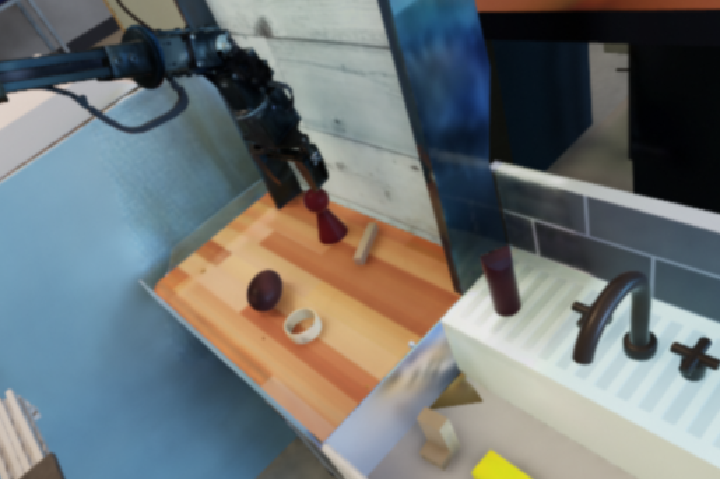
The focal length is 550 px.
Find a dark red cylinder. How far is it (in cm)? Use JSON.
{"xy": [508, 289], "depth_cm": 49.3}
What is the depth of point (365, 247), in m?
0.640
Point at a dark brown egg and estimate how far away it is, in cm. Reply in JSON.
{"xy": [266, 300], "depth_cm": 61.1}
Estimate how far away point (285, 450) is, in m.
1.163
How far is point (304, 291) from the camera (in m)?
0.642
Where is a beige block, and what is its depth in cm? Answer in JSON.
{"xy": [441, 450], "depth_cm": 53.7}
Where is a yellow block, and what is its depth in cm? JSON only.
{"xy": [502, 475], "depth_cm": 48.6}
